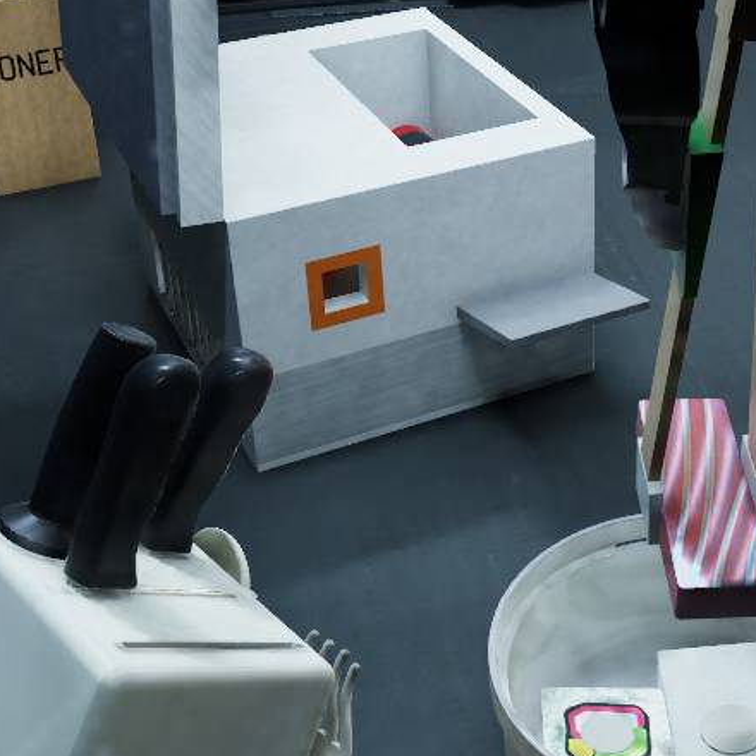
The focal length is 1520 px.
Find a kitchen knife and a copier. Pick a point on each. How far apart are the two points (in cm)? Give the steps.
Kitchen knife: at (136, 468), depth ≈ 34.3 cm
Copier: at (373, 152), depth ≈ 59.0 cm
Gap in the image plane ≈ 8.8 cm
Depth gap = 59.0 − 34.3 = 24.7 cm
Total distance = √(gap in the image plane² + depth gap²) = √(8.8² + 24.7²) = 26.2 cm
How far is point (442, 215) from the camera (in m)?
0.582
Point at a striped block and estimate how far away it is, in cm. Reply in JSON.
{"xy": [727, 543], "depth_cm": 39.4}
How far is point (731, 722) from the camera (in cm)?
44.7
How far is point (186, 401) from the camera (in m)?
0.348
